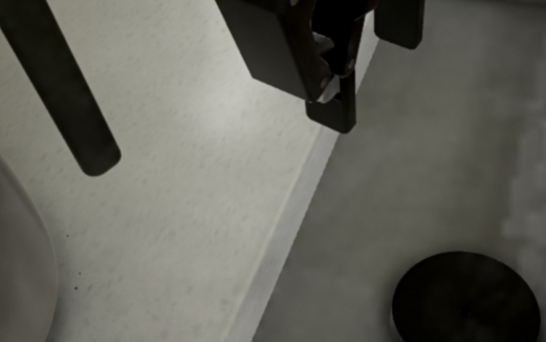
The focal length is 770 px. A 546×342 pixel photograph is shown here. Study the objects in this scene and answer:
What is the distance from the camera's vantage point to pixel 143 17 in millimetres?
483

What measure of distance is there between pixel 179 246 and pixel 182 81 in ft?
0.384

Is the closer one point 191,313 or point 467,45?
point 191,313

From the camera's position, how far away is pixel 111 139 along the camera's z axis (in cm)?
30.9

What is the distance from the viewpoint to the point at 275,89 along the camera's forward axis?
0.426 m

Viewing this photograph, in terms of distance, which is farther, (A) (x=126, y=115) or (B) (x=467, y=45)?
(B) (x=467, y=45)

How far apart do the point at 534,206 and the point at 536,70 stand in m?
0.149

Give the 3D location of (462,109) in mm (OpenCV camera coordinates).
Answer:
(154, -50, 628)

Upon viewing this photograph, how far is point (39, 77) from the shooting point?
27.4cm

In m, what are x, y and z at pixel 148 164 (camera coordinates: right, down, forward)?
(-0.064, -0.004, 0.396)

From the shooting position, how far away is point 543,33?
683 millimetres

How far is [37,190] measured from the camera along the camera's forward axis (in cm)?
39.1

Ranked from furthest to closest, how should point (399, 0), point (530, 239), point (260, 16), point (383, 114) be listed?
point (383, 114) → point (530, 239) → point (399, 0) → point (260, 16)

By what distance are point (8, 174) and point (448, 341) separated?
28.4cm

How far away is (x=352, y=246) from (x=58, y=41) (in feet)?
1.063

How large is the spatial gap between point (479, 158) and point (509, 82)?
93 mm

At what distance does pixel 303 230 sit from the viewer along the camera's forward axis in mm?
560

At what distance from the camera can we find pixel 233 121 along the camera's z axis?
1.352 feet

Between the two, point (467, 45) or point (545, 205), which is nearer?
point (545, 205)

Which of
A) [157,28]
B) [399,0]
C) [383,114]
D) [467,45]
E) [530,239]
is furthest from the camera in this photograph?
[467,45]

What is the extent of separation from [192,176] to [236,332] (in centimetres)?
8.8

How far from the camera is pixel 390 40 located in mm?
349

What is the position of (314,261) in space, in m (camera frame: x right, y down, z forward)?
(0.029, 0.064, 0.541)
